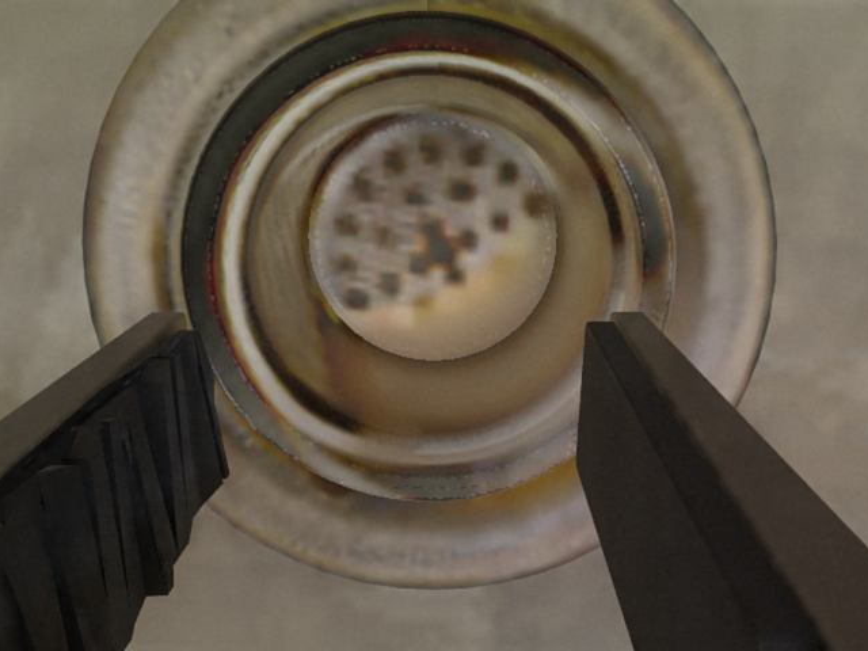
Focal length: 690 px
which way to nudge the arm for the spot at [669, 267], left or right right
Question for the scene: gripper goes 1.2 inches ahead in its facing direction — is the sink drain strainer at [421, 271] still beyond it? Yes
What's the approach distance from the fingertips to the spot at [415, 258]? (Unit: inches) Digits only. 3
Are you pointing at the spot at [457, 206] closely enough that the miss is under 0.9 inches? Yes
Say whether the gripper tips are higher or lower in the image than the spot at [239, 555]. Higher
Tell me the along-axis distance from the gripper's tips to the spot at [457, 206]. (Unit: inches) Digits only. 3
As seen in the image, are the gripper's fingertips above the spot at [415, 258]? No
